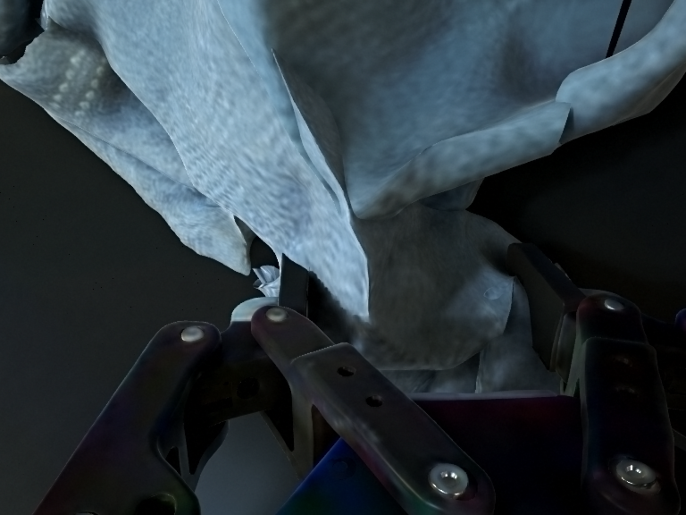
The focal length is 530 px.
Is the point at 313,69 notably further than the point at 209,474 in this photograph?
No

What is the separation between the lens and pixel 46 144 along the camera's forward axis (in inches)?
8.78

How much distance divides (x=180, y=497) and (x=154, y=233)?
169 mm

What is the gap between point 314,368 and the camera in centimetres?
9.4

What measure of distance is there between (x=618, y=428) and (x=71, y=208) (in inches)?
8.98

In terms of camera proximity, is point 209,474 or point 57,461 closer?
point 209,474

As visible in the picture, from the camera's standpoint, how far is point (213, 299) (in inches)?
9.19

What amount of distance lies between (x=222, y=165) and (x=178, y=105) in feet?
0.091

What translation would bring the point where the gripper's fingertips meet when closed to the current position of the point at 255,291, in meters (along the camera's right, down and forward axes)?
(-0.055, 0.011, 0.052)

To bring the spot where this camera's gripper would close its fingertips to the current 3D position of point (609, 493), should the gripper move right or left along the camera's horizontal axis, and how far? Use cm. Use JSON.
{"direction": "right", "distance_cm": 1.7}

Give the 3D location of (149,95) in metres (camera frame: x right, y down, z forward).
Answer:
(-0.063, -0.053, 0.171)

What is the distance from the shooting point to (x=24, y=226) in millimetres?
247

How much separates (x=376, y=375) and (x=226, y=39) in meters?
0.086

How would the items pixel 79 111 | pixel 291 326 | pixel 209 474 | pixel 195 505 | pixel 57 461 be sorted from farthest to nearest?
pixel 57 461 → pixel 209 474 → pixel 79 111 → pixel 291 326 → pixel 195 505

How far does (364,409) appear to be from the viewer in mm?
85

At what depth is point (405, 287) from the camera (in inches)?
5.34

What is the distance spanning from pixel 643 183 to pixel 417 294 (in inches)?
3.27

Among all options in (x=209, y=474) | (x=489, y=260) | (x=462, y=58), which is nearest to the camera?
(x=462, y=58)

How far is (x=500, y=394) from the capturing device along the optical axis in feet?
0.329

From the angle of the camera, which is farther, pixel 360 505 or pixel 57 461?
pixel 57 461

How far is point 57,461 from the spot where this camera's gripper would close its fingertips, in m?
0.277

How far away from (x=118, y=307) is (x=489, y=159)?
0.637 ft

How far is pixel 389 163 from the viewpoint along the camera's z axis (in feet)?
0.419

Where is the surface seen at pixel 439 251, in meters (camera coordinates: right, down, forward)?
(0.028, -0.002, 0.159)

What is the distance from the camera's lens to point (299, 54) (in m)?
0.121

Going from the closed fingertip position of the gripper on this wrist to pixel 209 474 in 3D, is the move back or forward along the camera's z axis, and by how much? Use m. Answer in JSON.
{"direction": "forward", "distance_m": 0.113}

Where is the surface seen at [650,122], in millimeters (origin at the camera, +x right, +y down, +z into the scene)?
(89, -39, 160)
